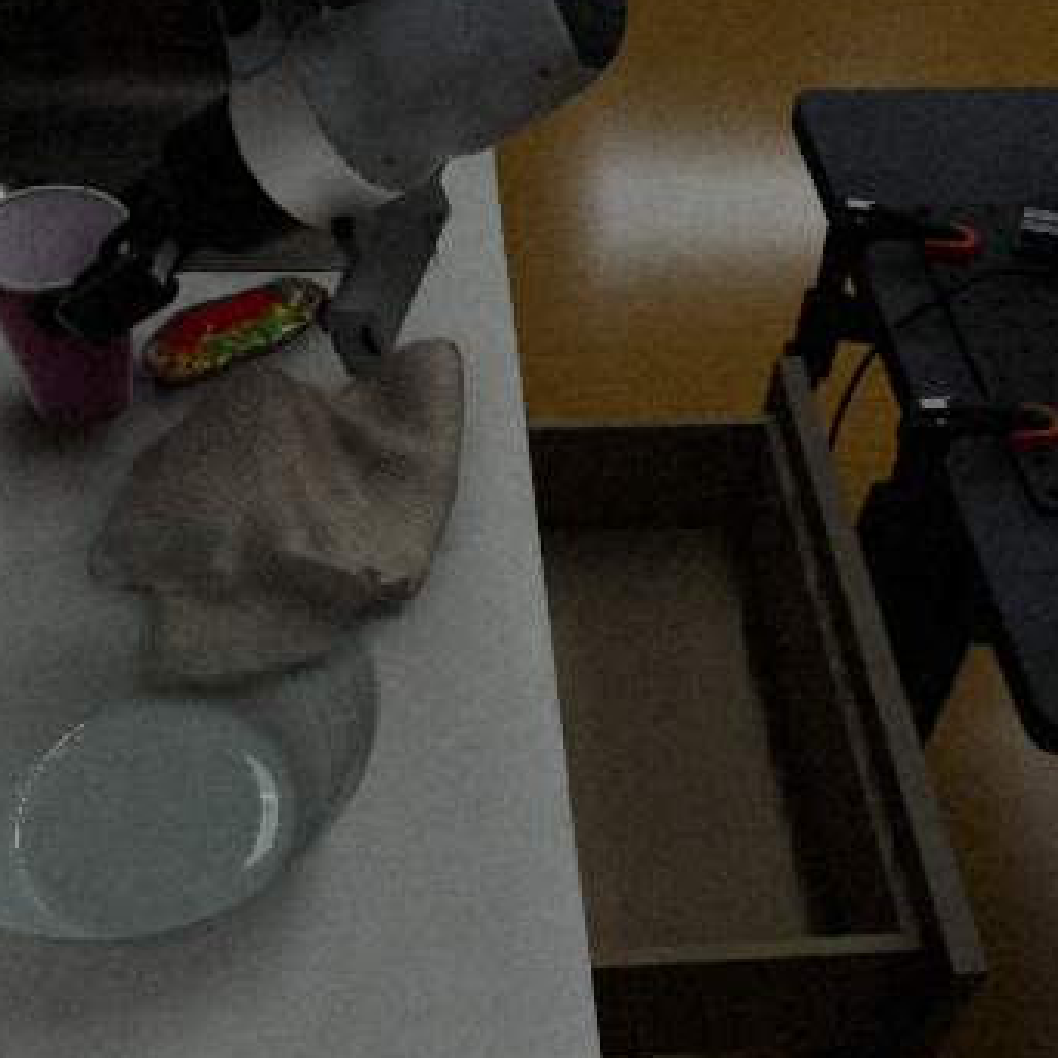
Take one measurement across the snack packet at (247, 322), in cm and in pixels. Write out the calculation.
Real size ≈ 12.4 cm
Edge pixels: (145, 366), (327, 289)
Apparent size = √((327 - 145)² + (366 - 289)²) = 198 px
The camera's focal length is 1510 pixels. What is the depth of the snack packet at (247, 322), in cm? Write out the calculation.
Distance from the camera = focal length × real size / apparent size = 1510 × 12.4 / 198 = 94.6 cm
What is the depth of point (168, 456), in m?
0.804
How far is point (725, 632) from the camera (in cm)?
100.6
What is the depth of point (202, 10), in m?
1.260
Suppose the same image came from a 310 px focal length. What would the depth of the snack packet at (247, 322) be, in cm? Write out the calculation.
Distance from the camera = focal length × real size / apparent size = 310 × 12.4 / 198 = 19.4 cm
